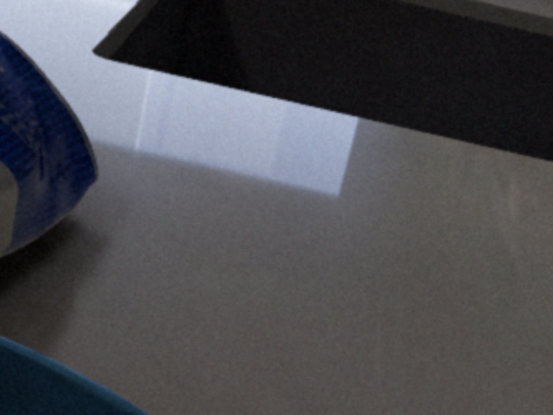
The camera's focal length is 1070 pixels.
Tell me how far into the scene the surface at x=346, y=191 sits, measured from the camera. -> 455mm
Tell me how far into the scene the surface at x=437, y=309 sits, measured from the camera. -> 362mm
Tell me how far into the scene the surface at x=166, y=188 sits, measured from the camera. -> 412mm
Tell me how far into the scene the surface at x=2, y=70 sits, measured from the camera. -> 323mm
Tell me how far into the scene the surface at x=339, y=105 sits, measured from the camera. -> 1158mm
